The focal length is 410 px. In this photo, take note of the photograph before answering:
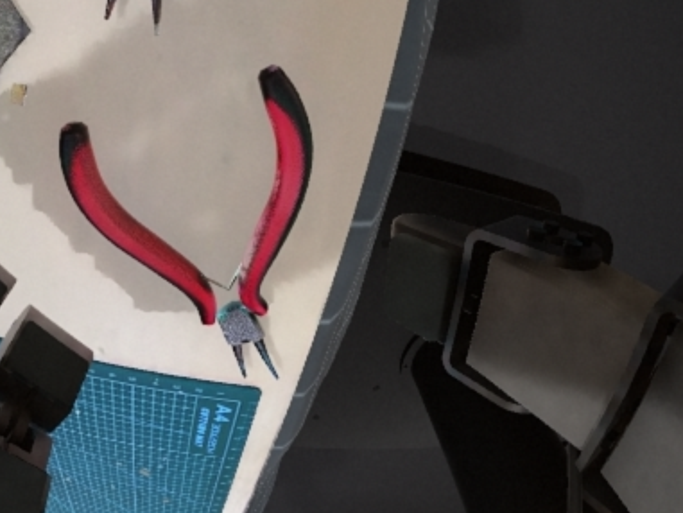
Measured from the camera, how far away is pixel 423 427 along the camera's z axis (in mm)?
812

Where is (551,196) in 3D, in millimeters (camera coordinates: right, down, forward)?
(455, -120, 809)

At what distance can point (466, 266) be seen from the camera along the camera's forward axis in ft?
0.276

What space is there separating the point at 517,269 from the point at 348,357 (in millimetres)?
611

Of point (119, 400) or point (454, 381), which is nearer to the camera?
point (119, 400)

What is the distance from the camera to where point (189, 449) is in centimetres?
19.6

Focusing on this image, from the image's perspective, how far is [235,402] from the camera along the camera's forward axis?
0.183m

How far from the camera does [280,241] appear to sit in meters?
0.137

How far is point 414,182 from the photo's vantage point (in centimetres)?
53.4

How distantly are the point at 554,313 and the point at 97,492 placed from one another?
11.22 inches

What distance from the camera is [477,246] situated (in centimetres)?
8.3

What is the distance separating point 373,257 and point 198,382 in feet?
1.386

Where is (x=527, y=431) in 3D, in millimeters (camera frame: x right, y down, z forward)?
(246, 218, 464)

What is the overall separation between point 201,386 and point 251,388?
0.076 ft

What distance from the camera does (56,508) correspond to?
8.69 inches

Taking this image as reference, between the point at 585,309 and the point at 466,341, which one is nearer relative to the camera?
the point at 585,309

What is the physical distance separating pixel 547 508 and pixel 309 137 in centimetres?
47.3

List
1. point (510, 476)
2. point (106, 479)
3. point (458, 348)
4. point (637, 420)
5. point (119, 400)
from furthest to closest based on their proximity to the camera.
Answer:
1. point (510, 476)
2. point (106, 479)
3. point (119, 400)
4. point (458, 348)
5. point (637, 420)

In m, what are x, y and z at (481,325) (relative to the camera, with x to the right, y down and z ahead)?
(0.030, 0.015, 0.084)

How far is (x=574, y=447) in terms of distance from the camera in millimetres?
65

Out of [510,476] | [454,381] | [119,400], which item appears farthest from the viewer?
[454,381]

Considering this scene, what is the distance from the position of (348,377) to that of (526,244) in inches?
25.53

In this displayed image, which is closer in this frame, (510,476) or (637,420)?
(637,420)
